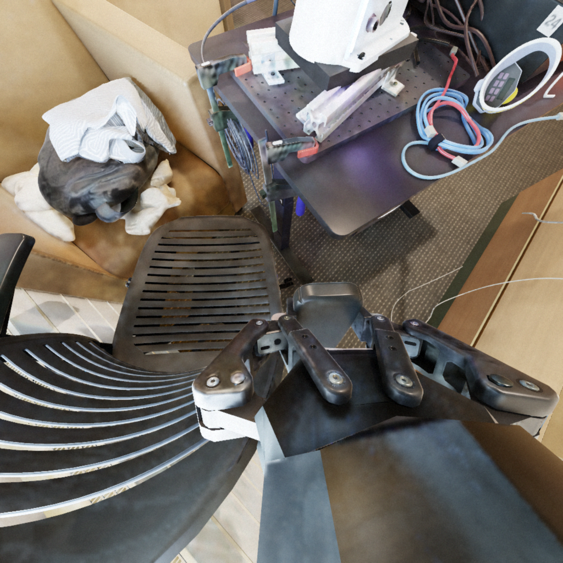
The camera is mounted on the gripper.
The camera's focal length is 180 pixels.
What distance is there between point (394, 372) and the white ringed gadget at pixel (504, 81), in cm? About 65.4 centimeters.
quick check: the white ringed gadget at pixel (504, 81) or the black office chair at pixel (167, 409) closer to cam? The black office chair.
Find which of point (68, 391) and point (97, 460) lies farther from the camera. Point (68, 391).
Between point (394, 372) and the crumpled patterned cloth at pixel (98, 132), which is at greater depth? The crumpled patterned cloth at pixel (98, 132).
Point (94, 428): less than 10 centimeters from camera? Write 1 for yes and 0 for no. 0
